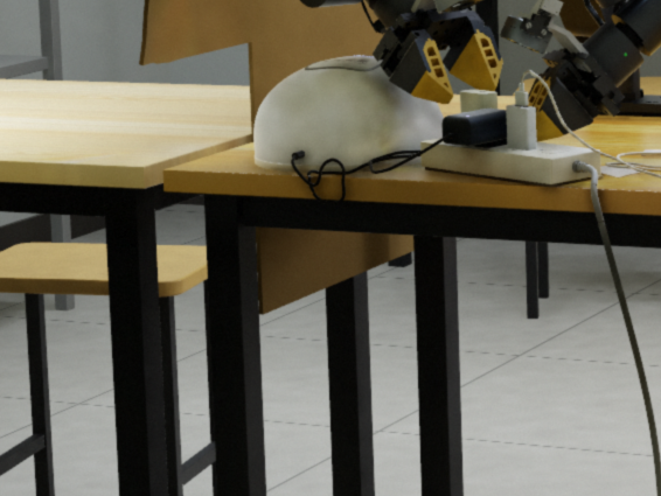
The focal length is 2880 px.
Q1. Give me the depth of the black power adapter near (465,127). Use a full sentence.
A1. The black power adapter near (465,127) sits 2.87 metres from the camera.

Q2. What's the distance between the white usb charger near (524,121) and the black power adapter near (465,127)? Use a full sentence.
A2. The real-world distance between the white usb charger near (524,121) and the black power adapter near (465,127) is approximately 0.06 metres.

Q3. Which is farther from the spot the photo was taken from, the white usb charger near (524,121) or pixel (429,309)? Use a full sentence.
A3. Given the white usb charger near (524,121) and pixel (429,309), the farther one from the lens is pixel (429,309).

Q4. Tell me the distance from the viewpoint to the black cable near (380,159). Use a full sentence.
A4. Looking through the camera, the black cable near (380,159) is about 2.95 metres away.

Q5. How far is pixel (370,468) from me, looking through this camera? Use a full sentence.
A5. The camera is separated from pixel (370,468) by 3.60 metres.

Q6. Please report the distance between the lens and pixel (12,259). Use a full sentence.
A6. In this image, the depth of pixel (12,259) is roughly 4.13 metres.

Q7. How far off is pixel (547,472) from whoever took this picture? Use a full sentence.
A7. Seen from the camera, pixel (547,472) lies at a depth of 4.61 metres.

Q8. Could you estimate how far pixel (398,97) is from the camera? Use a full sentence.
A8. The picture puts pixel (398,97) at a depth of 2.98 metres.

